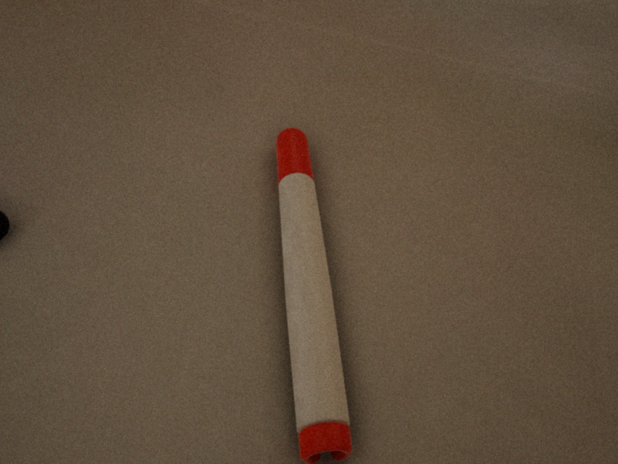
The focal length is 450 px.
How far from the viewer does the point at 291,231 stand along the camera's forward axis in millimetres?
118

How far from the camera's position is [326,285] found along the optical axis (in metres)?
0.108

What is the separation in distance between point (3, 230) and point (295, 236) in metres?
0.079

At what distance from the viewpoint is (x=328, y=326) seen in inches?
3.93

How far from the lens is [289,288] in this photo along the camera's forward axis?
0.354ft

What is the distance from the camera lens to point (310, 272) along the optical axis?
108 mm

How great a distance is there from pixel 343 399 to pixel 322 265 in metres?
0.033

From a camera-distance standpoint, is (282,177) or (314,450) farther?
(282,177)

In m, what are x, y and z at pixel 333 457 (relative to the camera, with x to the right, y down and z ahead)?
(0.005, 0.044, 0.089)

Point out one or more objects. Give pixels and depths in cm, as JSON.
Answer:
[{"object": "red cap", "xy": [287, 150], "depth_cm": 13.9}, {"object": "white marker", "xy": [301, 280], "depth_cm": 10.7}]

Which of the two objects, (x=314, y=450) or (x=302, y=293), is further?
(x=302, y=293)

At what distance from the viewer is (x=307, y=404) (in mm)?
89

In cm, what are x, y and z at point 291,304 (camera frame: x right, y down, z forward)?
(-0.4, 1.7, 10.5)

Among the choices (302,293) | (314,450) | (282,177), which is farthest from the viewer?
(282,177)

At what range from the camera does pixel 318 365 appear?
0.305 ft

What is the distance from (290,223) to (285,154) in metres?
0.029

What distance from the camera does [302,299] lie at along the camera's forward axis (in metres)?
0.104
